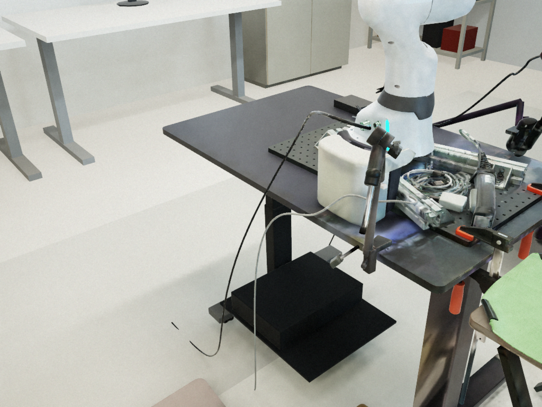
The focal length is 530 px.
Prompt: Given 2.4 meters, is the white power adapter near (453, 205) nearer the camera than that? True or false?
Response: true

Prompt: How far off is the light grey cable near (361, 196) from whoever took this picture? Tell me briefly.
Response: Close to 1.01 meters.

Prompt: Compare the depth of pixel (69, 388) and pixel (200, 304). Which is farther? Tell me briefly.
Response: Looks like pixel (200, 304).

